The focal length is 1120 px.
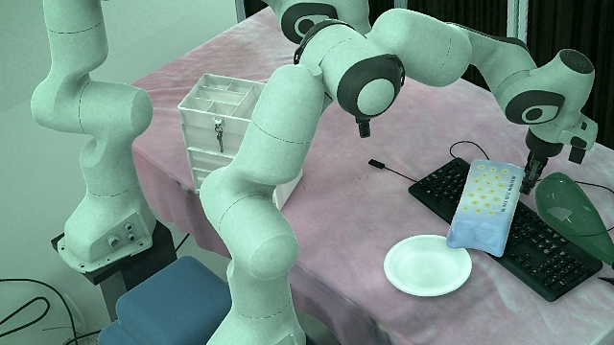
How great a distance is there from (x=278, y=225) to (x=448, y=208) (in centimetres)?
65.1

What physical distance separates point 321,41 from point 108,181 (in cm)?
68.2

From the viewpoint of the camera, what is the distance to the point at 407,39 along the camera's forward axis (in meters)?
1.843

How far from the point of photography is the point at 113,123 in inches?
87.29

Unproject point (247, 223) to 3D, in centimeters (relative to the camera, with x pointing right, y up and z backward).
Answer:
(-10.1, -8.6, -189.3)

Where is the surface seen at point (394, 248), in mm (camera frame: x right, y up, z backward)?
(183, -159, -2349)

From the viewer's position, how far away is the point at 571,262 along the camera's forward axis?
2.276 m

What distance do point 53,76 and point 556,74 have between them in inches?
38.09

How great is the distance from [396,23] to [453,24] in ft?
0.664

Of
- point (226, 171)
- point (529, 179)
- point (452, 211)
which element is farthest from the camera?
point (452, 211)

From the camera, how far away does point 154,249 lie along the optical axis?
8.152 feet

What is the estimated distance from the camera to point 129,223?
240.0 centimetres

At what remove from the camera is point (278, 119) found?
1.828 meters

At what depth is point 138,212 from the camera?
2.400 metres

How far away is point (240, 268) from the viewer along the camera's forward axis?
1.937m

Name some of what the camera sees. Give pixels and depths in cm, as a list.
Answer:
- black keyboard [545, 263]: 228.0 cm
- white plate [423, 261]: 234.0 cm

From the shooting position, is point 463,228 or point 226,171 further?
point 463,228

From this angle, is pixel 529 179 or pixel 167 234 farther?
pixel 167 234
